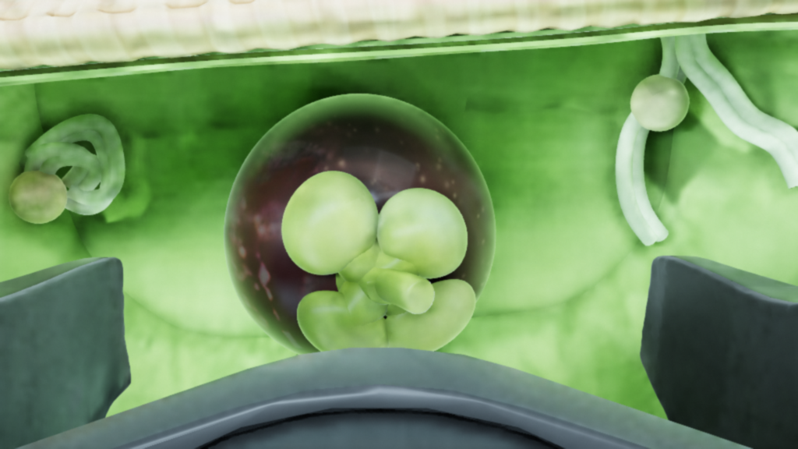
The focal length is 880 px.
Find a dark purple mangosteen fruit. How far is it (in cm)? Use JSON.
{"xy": [337, 175], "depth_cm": 17.3}
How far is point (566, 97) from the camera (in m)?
0.22
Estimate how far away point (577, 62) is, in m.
0.22
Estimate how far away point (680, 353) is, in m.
0.14
